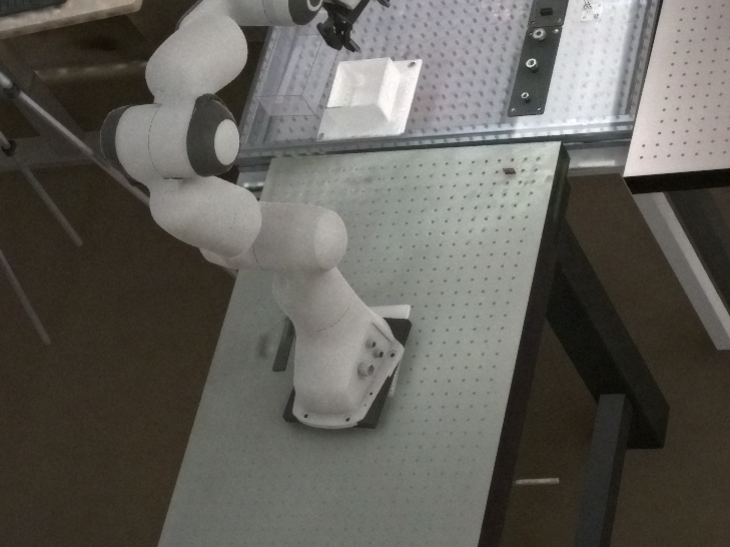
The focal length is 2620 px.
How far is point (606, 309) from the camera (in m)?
4.786
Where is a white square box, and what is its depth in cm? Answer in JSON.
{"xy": [378, 84], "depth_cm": 480.5}
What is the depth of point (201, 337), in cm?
564.1
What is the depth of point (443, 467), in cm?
420.9
